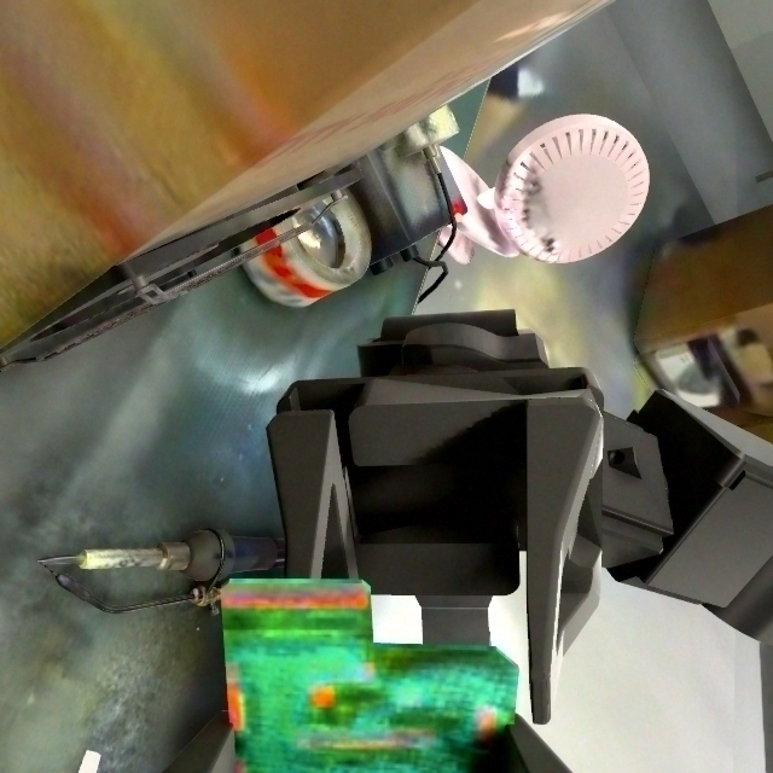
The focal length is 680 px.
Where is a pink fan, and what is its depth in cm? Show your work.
Position in the image: (597, 197)
Opposite edges: (542, 125), (551, 263)
Apparent size = √((551 − 542)² + (263 − 125)²) = 138 px
Actual size ≈ 12.1 cm
Depth = focal length × actual size / apparent size = 680 × 12.1 / 138 = 59.6 cm
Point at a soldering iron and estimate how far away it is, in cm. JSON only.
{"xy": [231, 553], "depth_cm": 35.6}
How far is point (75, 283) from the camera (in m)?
0.22
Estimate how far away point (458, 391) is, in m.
0.21
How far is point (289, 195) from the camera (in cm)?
28.5
